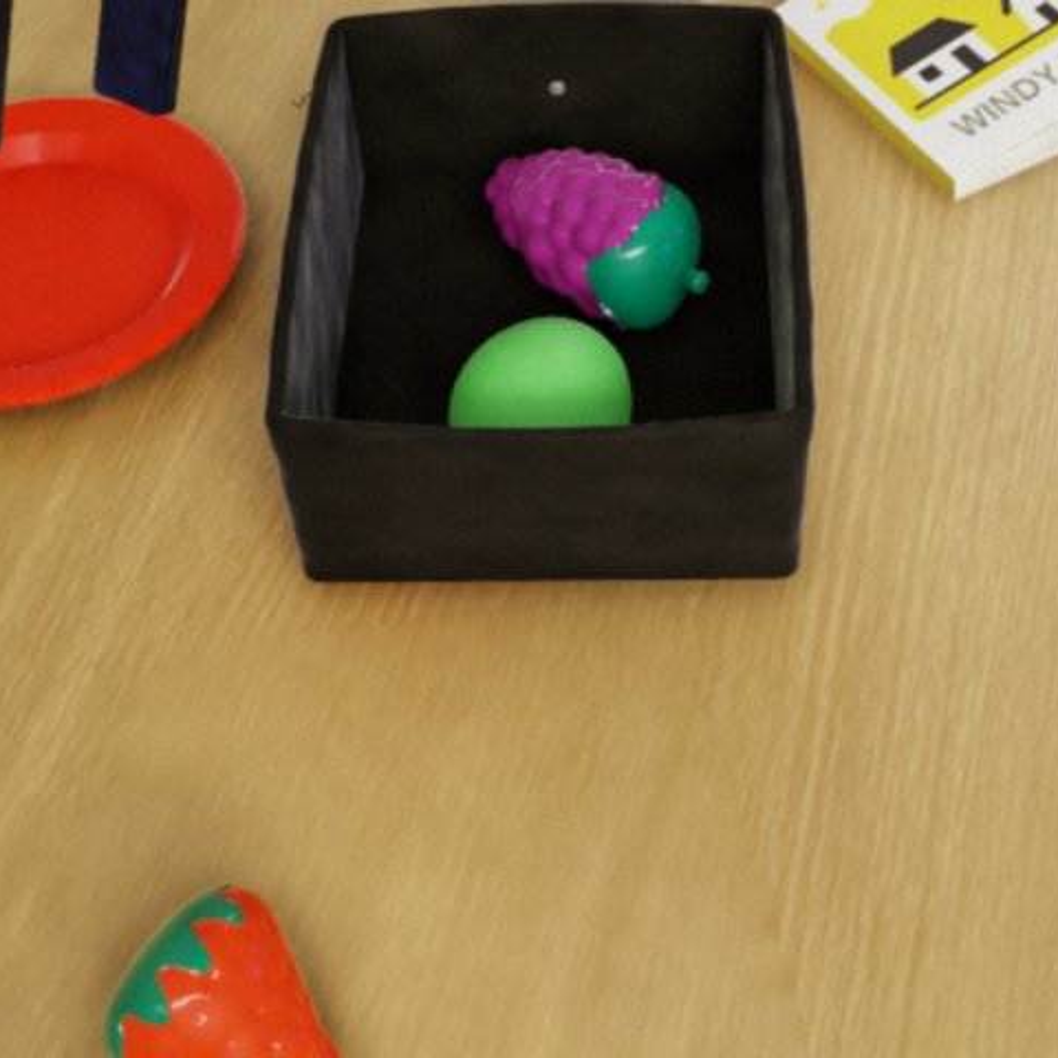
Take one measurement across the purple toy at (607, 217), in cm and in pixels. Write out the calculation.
Physical size ≈ 4.1 cm
Edges: (560, 293), (637, 172)
Apparent size = √((637 − 560)² + (293 − 172)²) = 143 px
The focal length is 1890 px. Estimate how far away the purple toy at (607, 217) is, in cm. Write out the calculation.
Distance = focal length × physical size / apparent size = 1890 × 4.1 / 143 = 54.2 cm
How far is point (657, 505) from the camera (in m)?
0.481
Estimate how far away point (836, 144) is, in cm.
61.6
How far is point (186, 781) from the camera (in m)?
0.479
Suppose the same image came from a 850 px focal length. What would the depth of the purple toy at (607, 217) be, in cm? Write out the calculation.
Distance = focal length × physical size / apparent size = 850 × 4.1 / 143 = 24.4 cm
